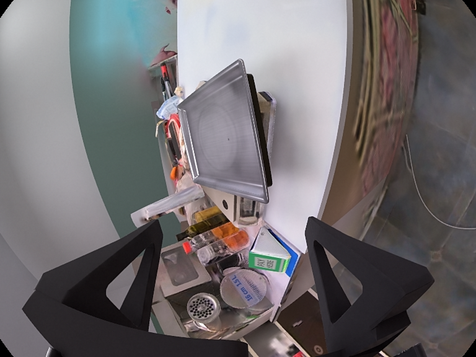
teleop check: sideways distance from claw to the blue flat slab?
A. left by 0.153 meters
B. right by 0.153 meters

B.

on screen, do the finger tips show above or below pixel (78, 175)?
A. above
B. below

B.

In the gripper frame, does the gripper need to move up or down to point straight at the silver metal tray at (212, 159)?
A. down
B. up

A.

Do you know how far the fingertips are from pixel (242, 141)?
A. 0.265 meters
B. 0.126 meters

A.

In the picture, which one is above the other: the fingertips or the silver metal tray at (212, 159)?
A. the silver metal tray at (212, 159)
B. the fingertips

A.

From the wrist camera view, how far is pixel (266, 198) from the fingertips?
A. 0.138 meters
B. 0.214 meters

B.

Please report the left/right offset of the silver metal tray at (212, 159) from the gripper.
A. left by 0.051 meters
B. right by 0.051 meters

A.

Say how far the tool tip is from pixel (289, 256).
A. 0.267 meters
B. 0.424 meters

B.

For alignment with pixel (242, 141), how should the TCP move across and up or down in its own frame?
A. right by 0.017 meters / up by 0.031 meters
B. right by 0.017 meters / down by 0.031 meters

B.

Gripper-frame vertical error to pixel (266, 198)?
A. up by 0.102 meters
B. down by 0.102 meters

B.

